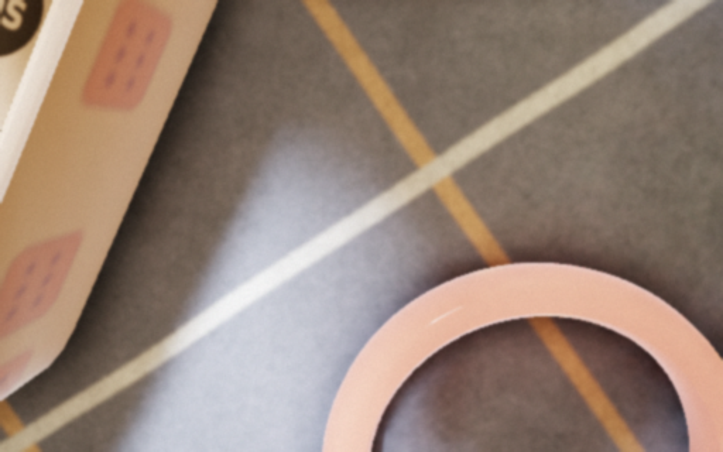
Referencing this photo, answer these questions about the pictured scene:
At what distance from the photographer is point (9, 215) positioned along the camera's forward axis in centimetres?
7.3

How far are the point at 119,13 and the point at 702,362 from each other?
101mm

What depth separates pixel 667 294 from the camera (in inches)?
4.56

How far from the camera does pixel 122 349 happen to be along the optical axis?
0.120m

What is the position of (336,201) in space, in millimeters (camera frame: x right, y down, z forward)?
(-4, -4, 116)

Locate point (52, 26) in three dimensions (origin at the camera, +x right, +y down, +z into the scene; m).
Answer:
(-0.030, -0.019, 0.062)

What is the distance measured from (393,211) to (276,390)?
0.040 meters

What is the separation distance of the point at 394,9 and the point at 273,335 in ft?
0.206

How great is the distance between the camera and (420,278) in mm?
117

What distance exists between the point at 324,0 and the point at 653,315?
76mm

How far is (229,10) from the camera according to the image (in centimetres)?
11.1

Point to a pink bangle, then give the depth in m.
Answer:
(644, 325), 0.104 m

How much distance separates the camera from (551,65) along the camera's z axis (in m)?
0.112

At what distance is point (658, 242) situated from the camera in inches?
4.53

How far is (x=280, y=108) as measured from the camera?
0.113m

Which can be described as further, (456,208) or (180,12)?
(456,208)

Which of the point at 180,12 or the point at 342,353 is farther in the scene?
the point at 342,353
